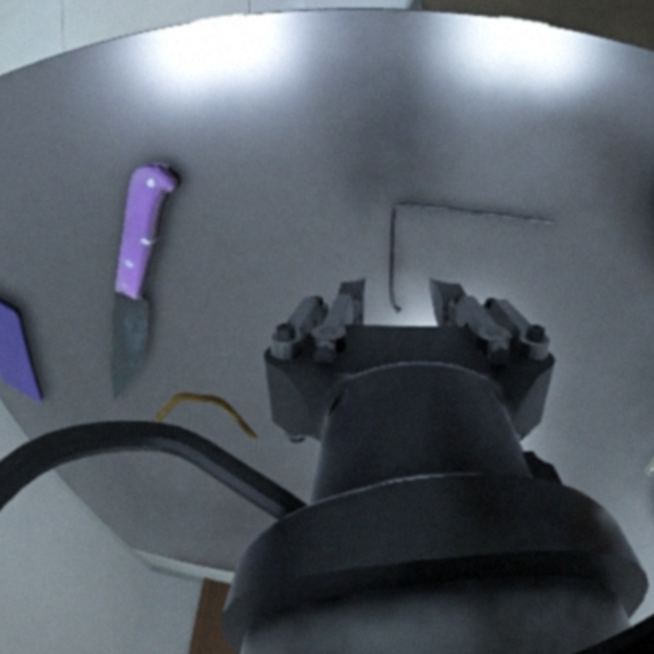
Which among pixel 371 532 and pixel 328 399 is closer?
pixel 371 532

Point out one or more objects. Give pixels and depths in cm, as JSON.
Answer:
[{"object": "knife", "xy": [130, 336], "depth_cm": 33.4}, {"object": "purple phone", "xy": [11, 341], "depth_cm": 37.1}]

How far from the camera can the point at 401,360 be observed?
0.396ft

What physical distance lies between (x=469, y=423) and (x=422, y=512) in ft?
0.11

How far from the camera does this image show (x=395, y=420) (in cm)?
7.5

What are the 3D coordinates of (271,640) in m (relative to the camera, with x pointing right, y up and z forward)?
(-0.009, -0.040, 0.041)

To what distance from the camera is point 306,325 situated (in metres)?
0.14

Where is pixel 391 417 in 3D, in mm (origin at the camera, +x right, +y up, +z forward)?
(12, -18, 77)

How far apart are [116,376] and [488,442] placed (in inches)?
15.36

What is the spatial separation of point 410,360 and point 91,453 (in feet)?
0.30

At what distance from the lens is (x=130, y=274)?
0.935 feet

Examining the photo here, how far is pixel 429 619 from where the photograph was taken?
35 mm

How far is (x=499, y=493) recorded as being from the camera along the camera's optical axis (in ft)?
0.15

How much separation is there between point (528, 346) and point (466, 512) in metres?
0.08

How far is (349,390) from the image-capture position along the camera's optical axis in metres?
0.10

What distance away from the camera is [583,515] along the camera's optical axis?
0.04 m

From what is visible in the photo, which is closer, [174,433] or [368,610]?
[368,610]
